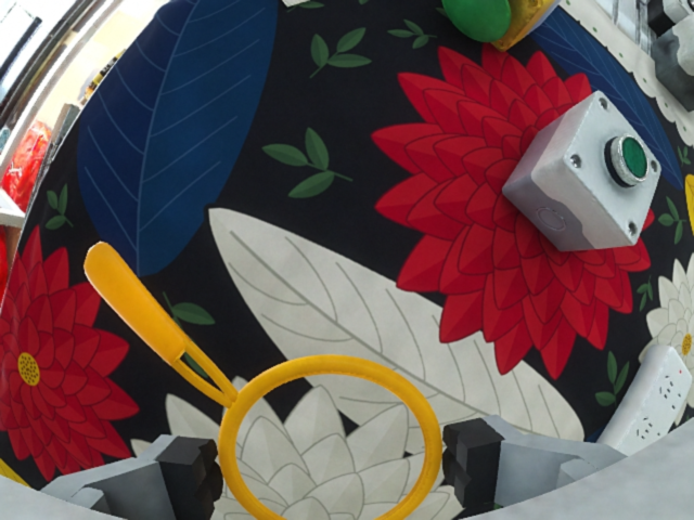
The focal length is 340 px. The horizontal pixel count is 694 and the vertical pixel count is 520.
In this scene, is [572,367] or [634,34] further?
[634,34]

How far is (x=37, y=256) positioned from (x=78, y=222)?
2.06 inches

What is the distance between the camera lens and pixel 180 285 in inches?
8.03

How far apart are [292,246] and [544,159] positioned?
16.0 centimetres

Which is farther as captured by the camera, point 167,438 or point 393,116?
point 393,116

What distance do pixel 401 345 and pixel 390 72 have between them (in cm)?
18.7

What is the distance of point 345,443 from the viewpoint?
20.4 centimetres

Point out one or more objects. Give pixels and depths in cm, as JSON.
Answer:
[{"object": "gray box", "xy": [606, 173], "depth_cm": 14.7}]

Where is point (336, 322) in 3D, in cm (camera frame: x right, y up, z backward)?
(-0.6, -3.8, -20.9)

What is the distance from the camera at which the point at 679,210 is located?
0.234 m

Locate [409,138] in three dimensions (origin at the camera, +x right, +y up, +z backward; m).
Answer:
(0.041, 0.081, -0.217)

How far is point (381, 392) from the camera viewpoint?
0.684 feet

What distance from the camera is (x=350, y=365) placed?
7.6cm

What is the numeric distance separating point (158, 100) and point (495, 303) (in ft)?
0.913

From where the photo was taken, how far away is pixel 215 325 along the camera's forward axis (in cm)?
20.4

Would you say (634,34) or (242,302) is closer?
(242,302)

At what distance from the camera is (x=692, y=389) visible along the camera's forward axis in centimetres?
22.8

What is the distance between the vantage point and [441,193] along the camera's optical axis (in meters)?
0.217
